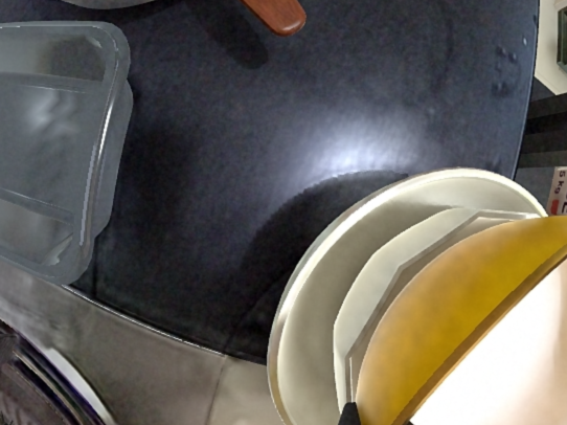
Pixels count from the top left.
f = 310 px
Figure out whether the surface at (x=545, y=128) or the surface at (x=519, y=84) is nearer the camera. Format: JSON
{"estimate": "surface at (x=519, y=84)"}
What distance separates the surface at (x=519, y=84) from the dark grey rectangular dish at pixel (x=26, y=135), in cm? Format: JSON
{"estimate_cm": 33.5}
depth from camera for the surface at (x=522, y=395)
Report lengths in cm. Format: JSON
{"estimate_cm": 10.7}
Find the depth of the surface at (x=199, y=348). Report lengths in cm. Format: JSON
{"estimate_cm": 15.8}
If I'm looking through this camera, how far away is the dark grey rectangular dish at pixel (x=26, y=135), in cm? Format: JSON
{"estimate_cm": 14.3}
